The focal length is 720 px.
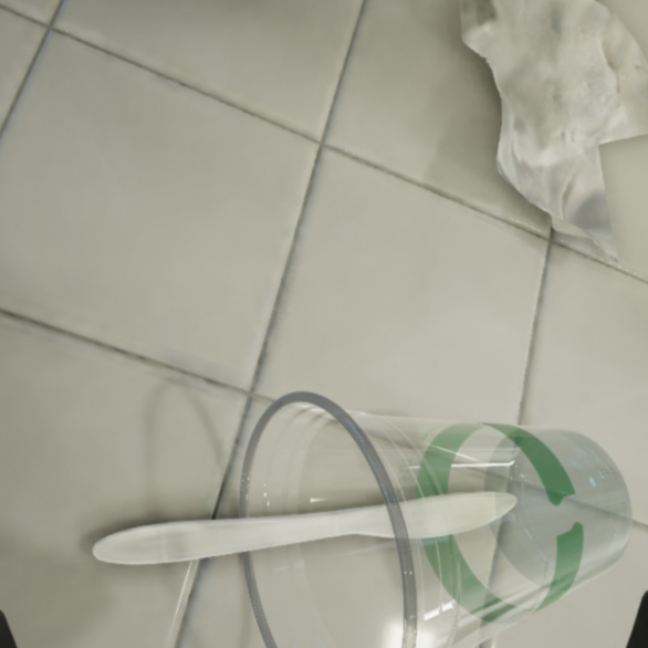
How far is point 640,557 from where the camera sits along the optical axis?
0.297 m

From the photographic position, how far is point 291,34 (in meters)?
0.306

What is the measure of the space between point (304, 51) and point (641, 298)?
7.35 inches

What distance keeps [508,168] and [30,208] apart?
0.185m

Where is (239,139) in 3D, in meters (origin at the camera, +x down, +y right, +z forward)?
(-0.072, -0.033, 0.285)

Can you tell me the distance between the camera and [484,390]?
0.293 meters

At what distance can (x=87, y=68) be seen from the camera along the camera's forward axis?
0.891 feet

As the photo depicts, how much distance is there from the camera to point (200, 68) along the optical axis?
288mm

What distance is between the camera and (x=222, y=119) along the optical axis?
0.285 meters

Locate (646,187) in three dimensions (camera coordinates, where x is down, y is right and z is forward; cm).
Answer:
(-6.5, 15.5, 35.2)

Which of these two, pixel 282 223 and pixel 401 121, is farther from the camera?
pixel 401 121

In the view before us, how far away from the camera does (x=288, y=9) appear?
0.309 m

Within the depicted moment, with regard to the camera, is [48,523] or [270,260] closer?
[48,523]

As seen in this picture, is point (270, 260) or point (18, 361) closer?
point (18, 361)

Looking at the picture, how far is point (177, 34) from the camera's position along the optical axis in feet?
0.945

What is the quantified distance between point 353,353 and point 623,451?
0.419 feet

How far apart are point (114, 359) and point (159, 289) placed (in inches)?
1.21
